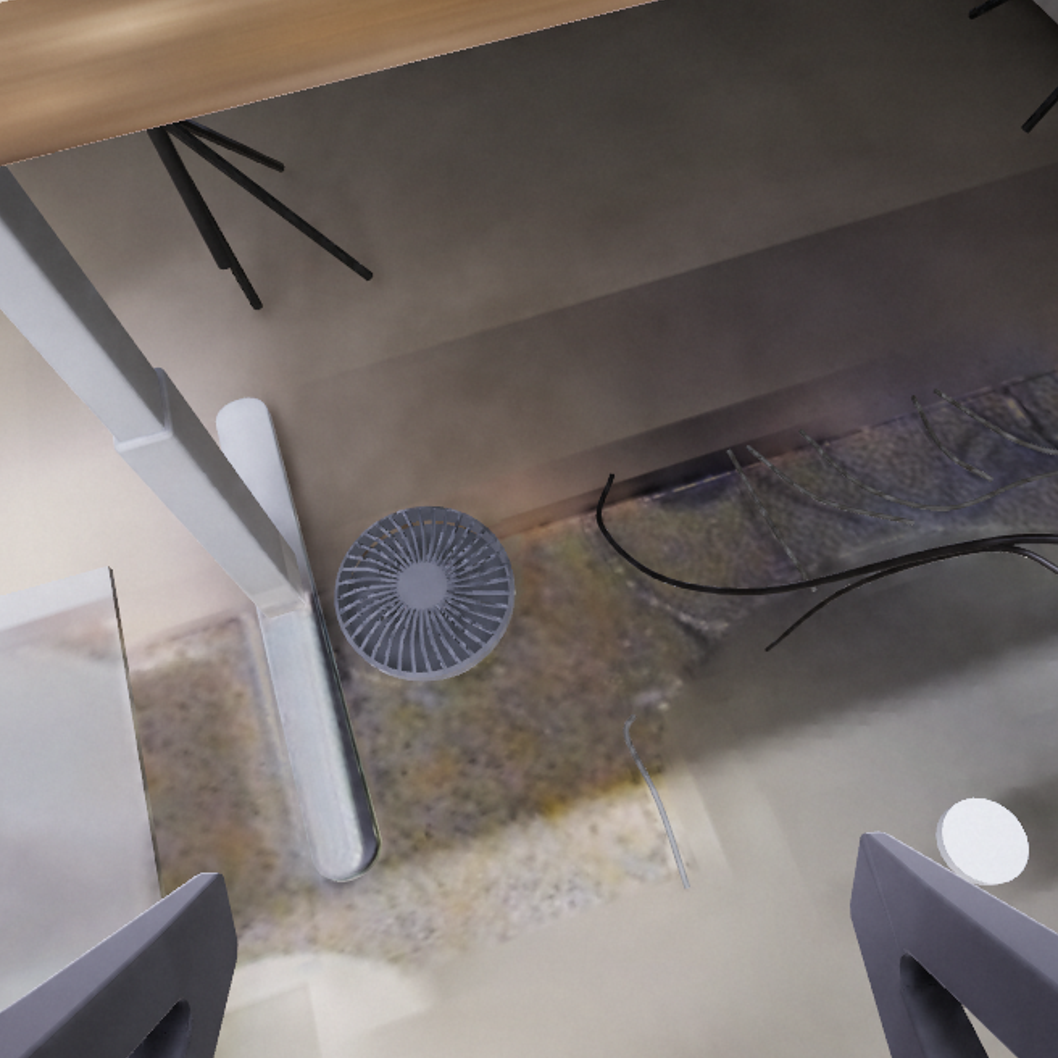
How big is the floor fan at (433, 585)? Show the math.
Actual span ≈ 20.9 cm
Opposite edges: (361, 657), (490, 529)
Span in pixels = √((490 - 361)² + (657 - 529)²) = 182 px
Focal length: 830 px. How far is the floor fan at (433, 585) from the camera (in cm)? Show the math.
Distance = focal length · actual span / span in pixels = 830 · 20.9 / 182 = 95.3 cm
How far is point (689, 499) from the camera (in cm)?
107.8
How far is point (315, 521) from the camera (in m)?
1.096
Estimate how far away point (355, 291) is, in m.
1.283
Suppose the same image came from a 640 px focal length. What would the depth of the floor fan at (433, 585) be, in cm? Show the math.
Distance = focal length · actual span / span in pixels = 640 · 20.9 / 182 = 73.5 cm
